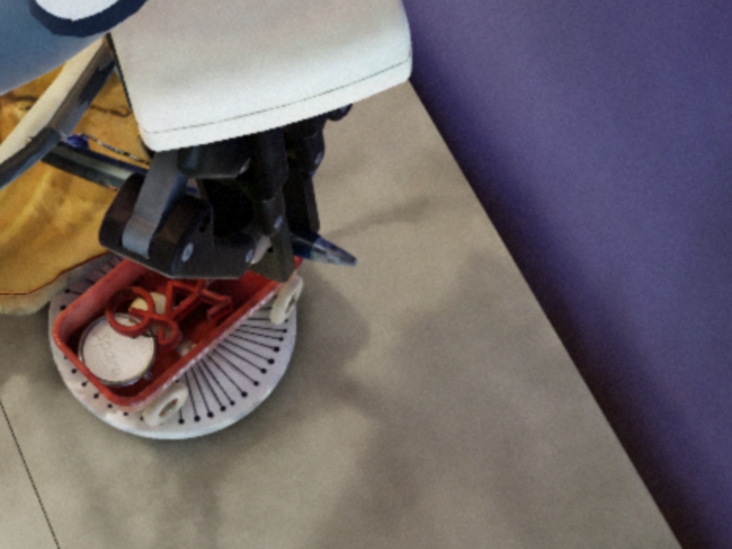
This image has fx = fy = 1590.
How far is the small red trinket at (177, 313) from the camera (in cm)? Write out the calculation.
Actual size ≈ 4.9 cm
Endpoints: (109, 324), (233, 305)
Size in the image = √((233 − 109)² + (324 − 305)²) = 125 px
Depth = focal length × actual size ÷ size in the image = 1590 × 4.9 ÷ 125 = 62.3 cm
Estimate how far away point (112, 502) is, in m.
0.640
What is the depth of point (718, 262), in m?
0.529
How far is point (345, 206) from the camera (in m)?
0.691
